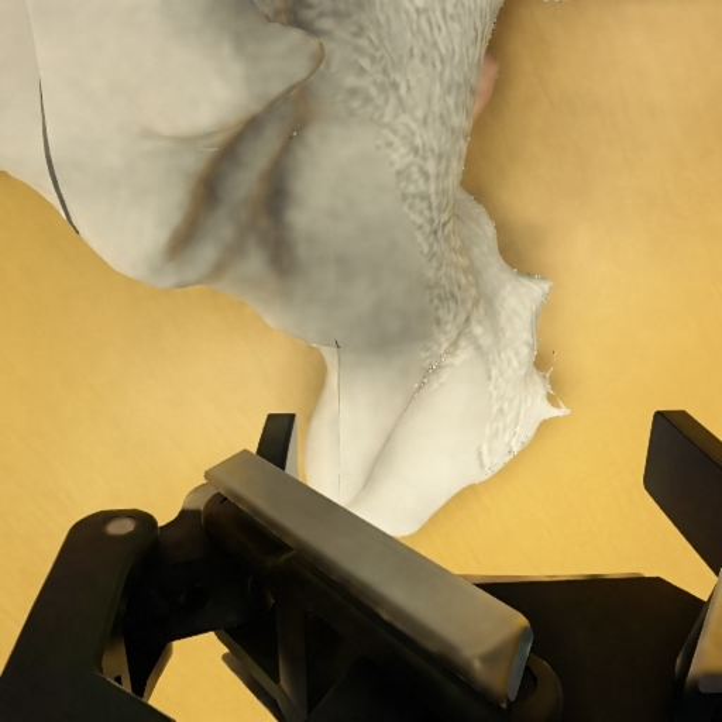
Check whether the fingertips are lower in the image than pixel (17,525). no
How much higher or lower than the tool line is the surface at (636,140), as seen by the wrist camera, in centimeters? 7 up
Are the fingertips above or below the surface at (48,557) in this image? above
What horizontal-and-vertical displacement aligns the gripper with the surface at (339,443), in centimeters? 3 to the left, 2 down
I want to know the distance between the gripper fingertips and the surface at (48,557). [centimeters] 20
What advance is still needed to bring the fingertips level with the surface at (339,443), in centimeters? 3
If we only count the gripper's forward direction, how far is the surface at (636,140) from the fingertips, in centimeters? 8
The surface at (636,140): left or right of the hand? right
